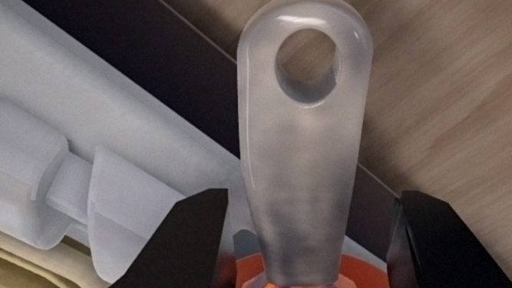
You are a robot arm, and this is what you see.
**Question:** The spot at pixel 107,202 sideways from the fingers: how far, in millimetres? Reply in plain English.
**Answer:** Relative to the jaws, the side-to-side position of the spot at pixel 107,202 is 50 mm left.

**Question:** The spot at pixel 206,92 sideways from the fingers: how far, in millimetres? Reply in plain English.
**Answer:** Relative to the jaws, the side-to-side position of the spot at pixel 206,92 is 32 mm left.

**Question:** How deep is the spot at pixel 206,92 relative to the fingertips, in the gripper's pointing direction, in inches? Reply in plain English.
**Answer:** Counting only the direction the gripper points, the spot at pixel 206,92 is ahead of the jaw tips by 2.1 in.

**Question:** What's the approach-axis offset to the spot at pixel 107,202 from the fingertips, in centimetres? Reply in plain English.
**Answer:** Ignoring sideways offset, the spot at pixel 107,202 is ahead of the fingertips along the tool axis by 0.7 cm.

